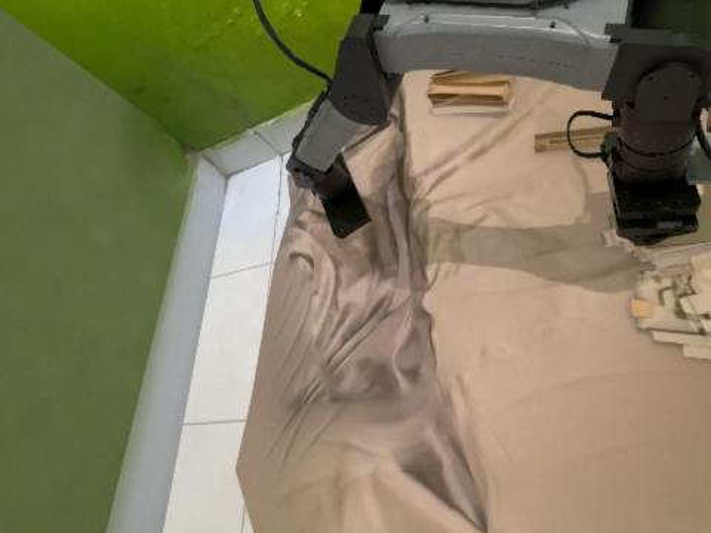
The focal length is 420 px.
Distance from camera: which is greater, the surface at (616, 162) or the folded tray near (448, 91)? Between the surface at (616, 162) and the folded tray near (448, 91), the greater distance from the camera belongs to the folded tray near (448, 91).
how far away is the surface at (643, 0) from the camera in this shot The distance between the lens and the surface at (643, 0) is 27.9 cm.
Measure the folded tray near (448, 91) to the surface at (665, 196), straight line. Measured point to point, the folded tray near (448, 91) and the surface at (665, 196) are 39.5 cm apart.
What's the distance to the surface at (665, 196) from the camera position? Relative to the camera, the surface at (665, 196) sits at a depth of 39.3 cm.
